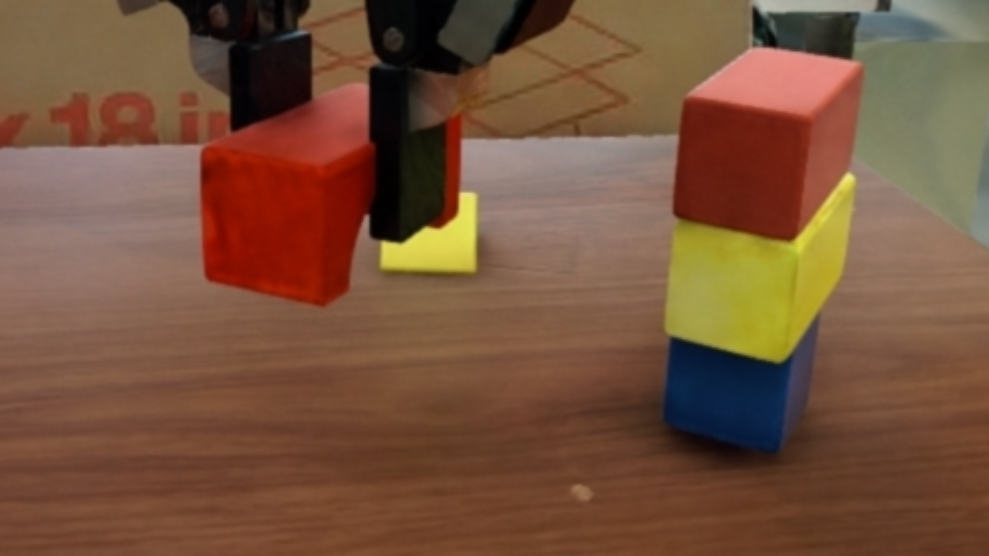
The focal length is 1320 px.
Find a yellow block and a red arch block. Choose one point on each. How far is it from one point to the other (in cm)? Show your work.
Yellow block: at (787, 280), depth ≈ 29.1 cm
Red arch block: at (275, 221), depth ≈ 25.9 cm
Offset across the image ≈ 10.8 cm
Depth offset = 29.1 − 25.9 = 3.2 cm
Straight-line distance = √(offset across the image² + depth offset²) = √(10.8² + 3.2²) = 11.3 cm
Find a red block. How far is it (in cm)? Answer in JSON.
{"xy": [731, 153], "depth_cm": 28.9}
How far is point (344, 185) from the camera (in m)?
0.259
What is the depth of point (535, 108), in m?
0.576
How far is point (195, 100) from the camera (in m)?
0.542
